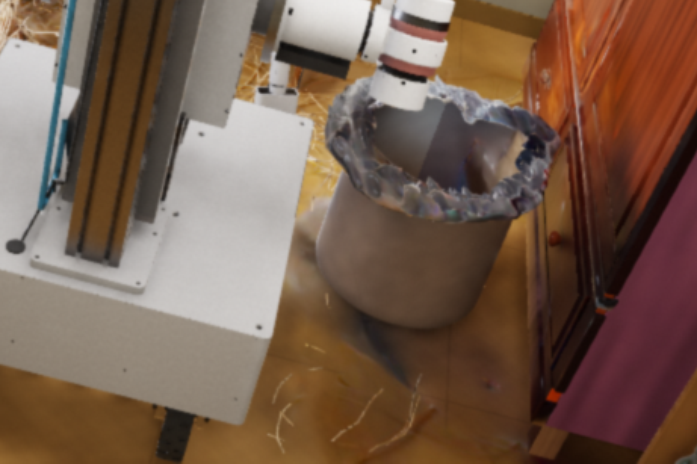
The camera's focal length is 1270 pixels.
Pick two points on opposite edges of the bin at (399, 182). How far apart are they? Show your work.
Actual span ~ 49.2 cm
Opposite edges: (374, 317), (459, 87)
Span in pixels = sqrt((459 - 374)**2 + (317 - 87)**2) = 245 px
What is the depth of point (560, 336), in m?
2.21
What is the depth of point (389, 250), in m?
2.40
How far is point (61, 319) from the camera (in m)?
1.84
